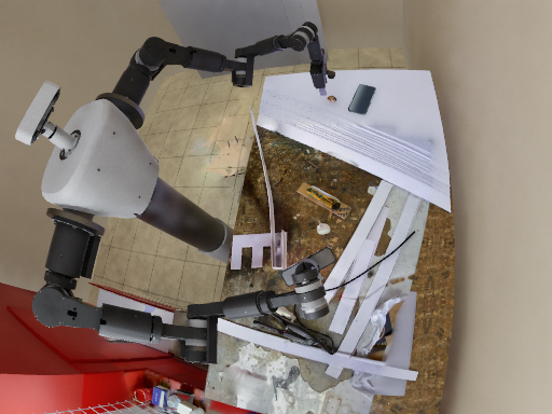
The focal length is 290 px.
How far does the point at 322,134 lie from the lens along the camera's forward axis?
1141 millimetres

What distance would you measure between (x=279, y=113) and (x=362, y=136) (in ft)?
1.289

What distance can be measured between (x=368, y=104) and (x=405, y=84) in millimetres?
218

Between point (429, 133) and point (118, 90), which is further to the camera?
point (429, 133)

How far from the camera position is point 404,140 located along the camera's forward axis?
1.003m

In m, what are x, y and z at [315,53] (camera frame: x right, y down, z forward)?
(0.135, -0.528, 0.884)

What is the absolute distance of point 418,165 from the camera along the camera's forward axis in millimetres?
960

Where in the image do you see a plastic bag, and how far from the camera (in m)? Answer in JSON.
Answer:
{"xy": [384, 342], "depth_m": 0.789}

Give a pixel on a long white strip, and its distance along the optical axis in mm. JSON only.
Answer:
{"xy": [353, 242], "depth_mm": 950}

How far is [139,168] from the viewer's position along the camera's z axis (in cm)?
73.5

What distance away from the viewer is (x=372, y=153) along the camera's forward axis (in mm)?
1042

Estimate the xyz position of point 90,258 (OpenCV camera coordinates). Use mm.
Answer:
(-489, 135, 637)

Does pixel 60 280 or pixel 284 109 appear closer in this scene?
pixel 60 280

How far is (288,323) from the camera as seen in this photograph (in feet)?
2.872

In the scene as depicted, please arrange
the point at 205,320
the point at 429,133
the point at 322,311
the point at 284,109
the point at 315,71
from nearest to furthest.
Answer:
the point at 322,311
the point at 205,320
the point at 315,71
the point at 429,133
the point at 284,109

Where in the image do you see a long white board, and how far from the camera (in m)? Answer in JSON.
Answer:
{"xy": [262, 340], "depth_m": 0.909}

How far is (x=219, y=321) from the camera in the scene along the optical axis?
0.978 meters

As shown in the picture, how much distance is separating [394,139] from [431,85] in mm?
361

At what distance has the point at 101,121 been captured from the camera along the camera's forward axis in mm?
595

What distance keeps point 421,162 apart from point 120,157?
0.986 metres

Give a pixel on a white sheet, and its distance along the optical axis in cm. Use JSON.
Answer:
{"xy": [392, 136], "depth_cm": 102.4}
